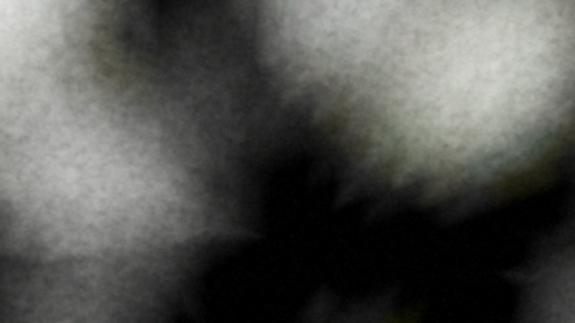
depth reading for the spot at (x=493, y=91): 23.4 inches
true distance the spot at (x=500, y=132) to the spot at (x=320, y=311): 5.7 inches
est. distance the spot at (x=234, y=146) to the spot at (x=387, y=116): 3.3 inches
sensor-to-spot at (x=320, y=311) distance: 25.1 inches
